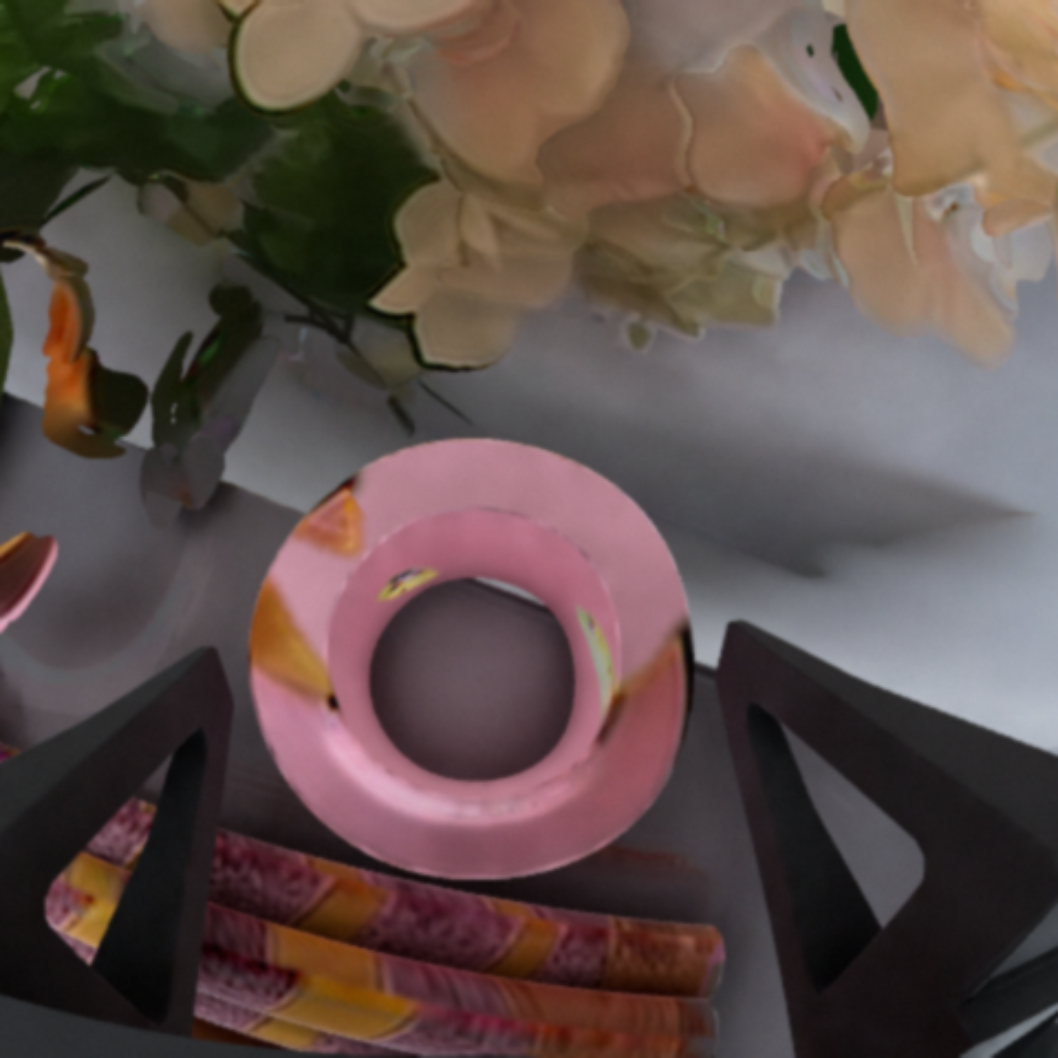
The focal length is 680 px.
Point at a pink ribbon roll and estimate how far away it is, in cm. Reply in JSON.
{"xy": [320, 627], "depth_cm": 10.7}
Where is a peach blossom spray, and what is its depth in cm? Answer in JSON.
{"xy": [986, 155], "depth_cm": 5.9}
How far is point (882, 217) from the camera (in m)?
0.086
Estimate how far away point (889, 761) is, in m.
0.062
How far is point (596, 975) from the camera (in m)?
0.110
